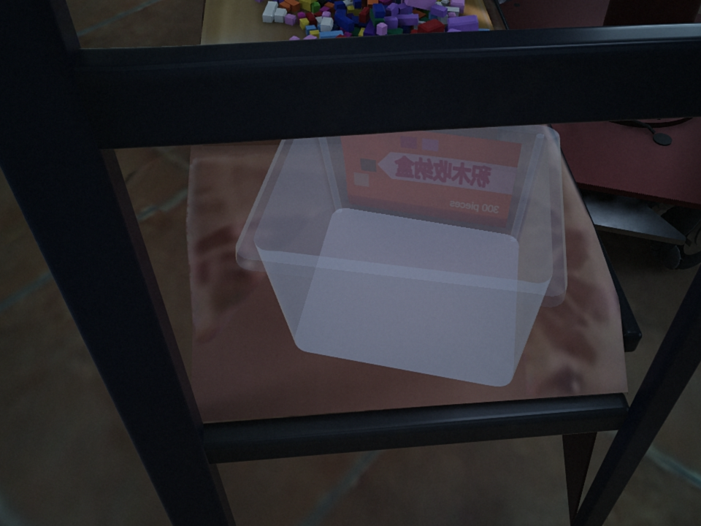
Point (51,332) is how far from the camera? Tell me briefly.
Its depth is about 112.3 cm.

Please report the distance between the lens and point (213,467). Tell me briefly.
Looks like 51.9 cm.

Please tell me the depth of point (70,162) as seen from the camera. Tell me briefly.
The depth is 29.7 cm.

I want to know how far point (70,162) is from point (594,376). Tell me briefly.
~38.0 cm

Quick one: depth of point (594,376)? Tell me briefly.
Approximately 51.3 cm.

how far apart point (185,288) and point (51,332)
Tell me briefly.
Roughly 20.6 cm.

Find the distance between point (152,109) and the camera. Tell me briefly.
Somewhere near 28.6 cm.

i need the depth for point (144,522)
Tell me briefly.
Somewhere near 92.2 cm.

